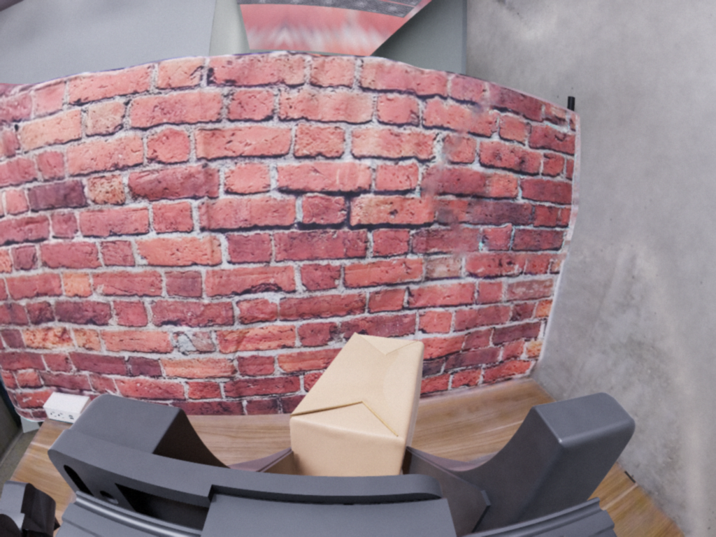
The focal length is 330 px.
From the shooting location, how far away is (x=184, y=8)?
90.7 centimetres

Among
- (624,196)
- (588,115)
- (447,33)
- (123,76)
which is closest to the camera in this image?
(123,76)

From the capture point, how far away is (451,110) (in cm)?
62.8

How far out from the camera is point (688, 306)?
448mm

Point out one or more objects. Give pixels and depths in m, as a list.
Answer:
- brown cardboard packing box (378, 377): 0.162 m

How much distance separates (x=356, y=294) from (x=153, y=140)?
0.523 metres

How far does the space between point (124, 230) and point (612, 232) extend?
111.4cm

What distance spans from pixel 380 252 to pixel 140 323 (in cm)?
56.1

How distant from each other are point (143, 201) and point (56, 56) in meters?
1.226

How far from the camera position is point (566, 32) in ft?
2.245

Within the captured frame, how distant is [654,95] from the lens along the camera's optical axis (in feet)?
1.558

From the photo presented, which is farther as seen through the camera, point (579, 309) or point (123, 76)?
point (579, 309)

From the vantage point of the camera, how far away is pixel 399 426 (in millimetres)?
122

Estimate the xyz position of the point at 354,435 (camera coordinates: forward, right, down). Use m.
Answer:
(0.119, -0.002, 0.065)

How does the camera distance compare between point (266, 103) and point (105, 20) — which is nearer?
point (266, 103)

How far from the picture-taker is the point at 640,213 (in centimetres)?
57.4

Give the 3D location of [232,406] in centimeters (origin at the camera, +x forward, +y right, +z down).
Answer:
(74.5, -31.5, 34.6)

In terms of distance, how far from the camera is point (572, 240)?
805mm
